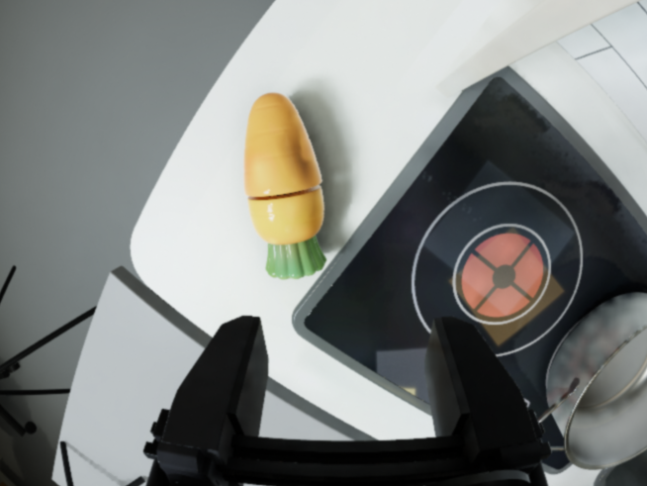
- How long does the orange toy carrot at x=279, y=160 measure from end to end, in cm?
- Approximately 8.6 centimeters
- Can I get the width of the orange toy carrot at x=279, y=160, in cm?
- Approximately 3.5 centimeters
